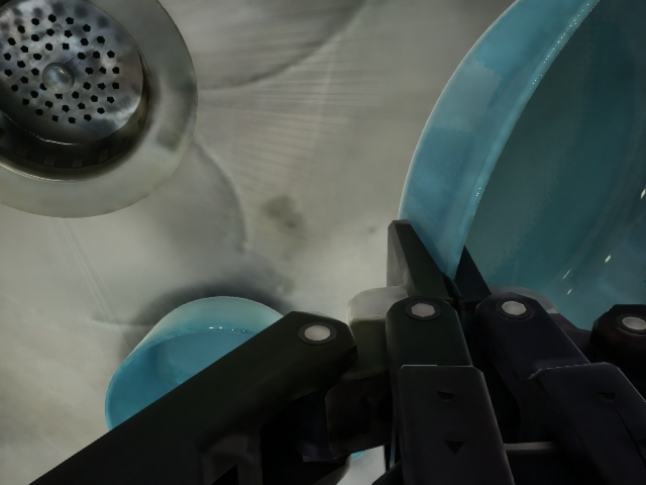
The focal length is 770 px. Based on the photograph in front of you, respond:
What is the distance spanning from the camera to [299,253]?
1.138ft

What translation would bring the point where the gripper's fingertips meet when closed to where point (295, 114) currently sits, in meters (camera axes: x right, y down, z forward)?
(-0.032, -0.055, 0.139)

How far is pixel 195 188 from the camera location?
0.33m

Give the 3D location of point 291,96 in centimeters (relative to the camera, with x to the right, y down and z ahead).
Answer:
(-1.3, -5.8, 30.8)

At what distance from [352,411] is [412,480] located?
0.116 feet

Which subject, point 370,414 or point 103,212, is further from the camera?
point 103,212

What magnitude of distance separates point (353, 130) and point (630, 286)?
0.13 m

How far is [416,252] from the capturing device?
0.501 feet

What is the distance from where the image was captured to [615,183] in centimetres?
24.1

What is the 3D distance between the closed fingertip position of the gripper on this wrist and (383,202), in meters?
0.16

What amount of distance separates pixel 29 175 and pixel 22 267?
47 millimetres

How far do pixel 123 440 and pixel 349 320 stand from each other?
50mm

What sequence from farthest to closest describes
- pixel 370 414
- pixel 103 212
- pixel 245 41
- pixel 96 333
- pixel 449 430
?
pixel 96 333, pixel 103 212, pixel 245 41, pixel 370 414, pixel 449 430

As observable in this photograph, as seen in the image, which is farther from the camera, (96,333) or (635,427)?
(96,333)

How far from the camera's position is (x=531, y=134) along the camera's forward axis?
0.20 metres

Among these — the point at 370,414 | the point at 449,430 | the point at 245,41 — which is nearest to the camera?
the point at 449,430

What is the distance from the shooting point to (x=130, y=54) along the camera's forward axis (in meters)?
0.32

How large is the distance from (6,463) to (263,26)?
24.1cm

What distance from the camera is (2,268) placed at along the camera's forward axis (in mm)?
343

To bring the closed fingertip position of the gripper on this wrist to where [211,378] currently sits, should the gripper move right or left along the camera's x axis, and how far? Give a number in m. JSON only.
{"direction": "left", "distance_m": 0.037}

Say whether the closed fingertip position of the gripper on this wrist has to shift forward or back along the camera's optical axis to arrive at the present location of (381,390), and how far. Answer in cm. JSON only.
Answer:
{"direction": "back", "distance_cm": 5.1}

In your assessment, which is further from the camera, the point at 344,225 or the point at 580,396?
the point at 344,225

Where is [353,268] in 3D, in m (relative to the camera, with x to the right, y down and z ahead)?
(0.014, 0.012, 0.352)

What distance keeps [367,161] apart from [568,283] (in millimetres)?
109

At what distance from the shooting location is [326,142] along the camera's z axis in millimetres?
319

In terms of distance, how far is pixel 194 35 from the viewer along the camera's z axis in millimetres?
294

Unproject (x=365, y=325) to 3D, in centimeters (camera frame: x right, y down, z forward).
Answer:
(0.7, 1.4, 13.3)
